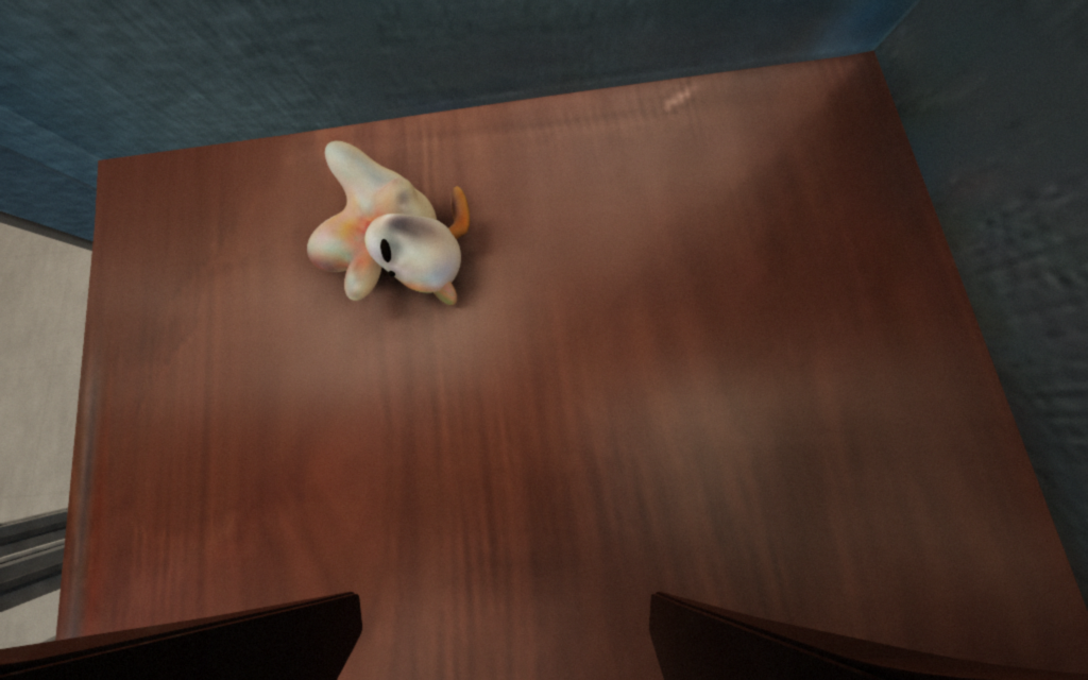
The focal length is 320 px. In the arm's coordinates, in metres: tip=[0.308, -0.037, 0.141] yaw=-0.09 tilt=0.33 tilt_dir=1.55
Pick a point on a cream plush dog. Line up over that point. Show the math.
Cream plush dog: pixel (354, 244)
Where the gripper would land: (521, 532)
Offset right in the picture ≈ -0.069 m
Offset up in the picture ≈ 0.114 m
Picture right, in the arm's axes = (cos(yaw), sin(yaw)) = (cos(-0.09), sin(-0.09)) = (0.996, -0.090)
Picture up, in the arm's axes = (-sin(yaw), cos(yaw)) = (0.090, 0.996)
Move = offset right · picture right + offset up · picture up = -0.069 · (0.996, -0.090) + 0.114 · (0.090, 0.996) = (-0.058, 0.120) m
Target = tip + move = (0.308, -0.037) + (-0.058, 0.120) = (0.250, 0.083) m
Distance to move = √((-0.058)² + 0.120²) = 0.133 m
Lined up to begin with (within 0.02 m)? 0.133 ≥ 0.02, so no
